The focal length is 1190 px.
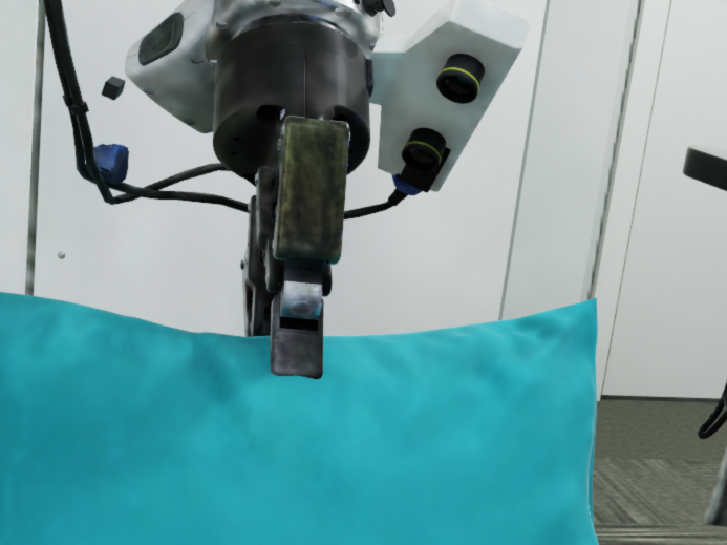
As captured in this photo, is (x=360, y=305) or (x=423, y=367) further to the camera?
(x=360, y=305)

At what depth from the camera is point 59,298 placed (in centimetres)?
181.9

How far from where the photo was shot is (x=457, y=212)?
1.940m

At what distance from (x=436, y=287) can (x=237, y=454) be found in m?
1.512

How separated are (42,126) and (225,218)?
30.5 cm

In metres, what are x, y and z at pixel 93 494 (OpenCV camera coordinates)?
(-0.101, 0.083, 0.444)

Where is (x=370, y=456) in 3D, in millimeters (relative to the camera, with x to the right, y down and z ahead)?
(3, 73, 471)

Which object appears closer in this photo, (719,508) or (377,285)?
(719,508)

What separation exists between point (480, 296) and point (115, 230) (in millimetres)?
607

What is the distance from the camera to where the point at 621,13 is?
192.1 centimetres

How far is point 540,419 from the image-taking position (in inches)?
19.88

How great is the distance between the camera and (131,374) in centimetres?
47.2

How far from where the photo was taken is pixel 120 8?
1.736 metres

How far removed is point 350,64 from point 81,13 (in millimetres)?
1262

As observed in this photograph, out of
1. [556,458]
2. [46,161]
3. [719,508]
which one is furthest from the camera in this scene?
[46,161]

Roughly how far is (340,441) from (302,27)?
0.651 feet

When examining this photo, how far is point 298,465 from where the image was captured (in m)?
0.465

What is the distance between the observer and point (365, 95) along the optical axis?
56.7cm

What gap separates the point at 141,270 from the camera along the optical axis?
183.8cm

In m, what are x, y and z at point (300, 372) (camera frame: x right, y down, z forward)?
(-0.026, 0.041, 0.489)

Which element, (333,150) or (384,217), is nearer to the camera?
(333,150)

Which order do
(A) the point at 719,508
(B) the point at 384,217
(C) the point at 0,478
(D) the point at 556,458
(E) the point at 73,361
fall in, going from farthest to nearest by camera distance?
1. (B) the point at 384,217
2. (A) the point at 719,508
3. (D) the point at 556,458
4. (E) the point at 73,361
5. (C) the point at 0,478

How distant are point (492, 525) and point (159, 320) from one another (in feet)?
4.728
